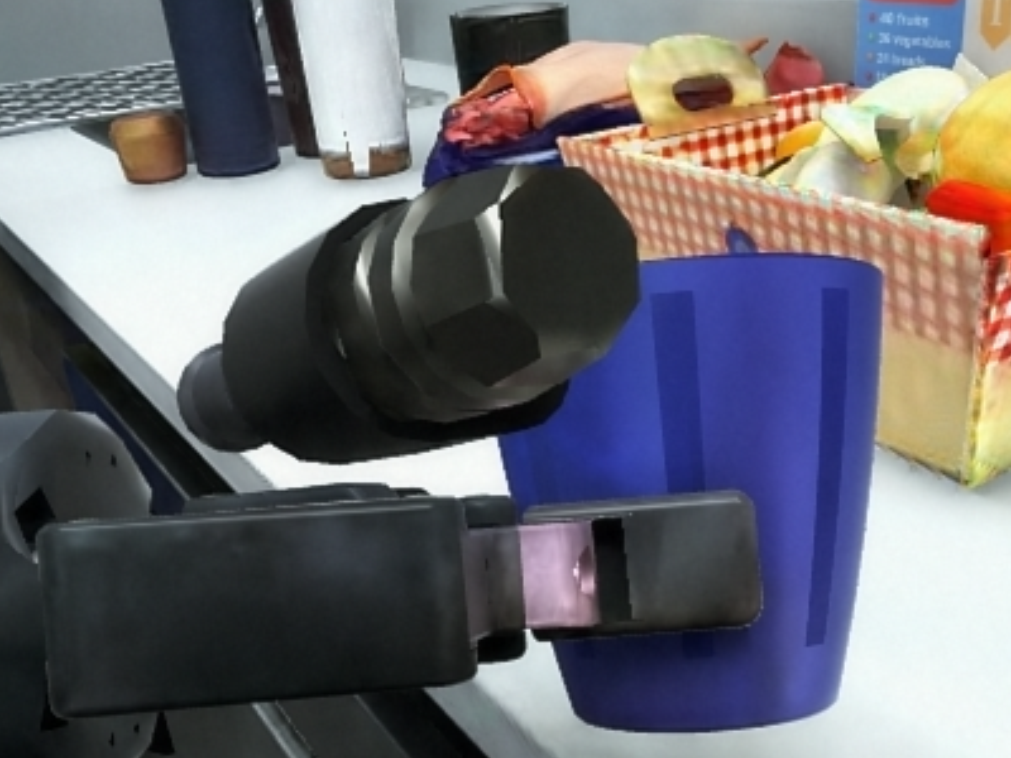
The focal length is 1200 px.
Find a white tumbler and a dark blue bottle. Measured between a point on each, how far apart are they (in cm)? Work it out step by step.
White tumbler: at (342, 104), depth ≈ 95.2 cm
Dark blue bottle: at (211, 49), depth ≈ 97.8 cm
Difference in the image plane ≈ 12.4 cm
Depth difference = 97.8 - 95.2 = 2.6 cm
Distance = √(difference in the image plane² + depth difference²) = √(12.4² + 2.6²) = 12.7 cm
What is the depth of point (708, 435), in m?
0.196
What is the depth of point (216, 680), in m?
0.165
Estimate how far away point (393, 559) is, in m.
0.167
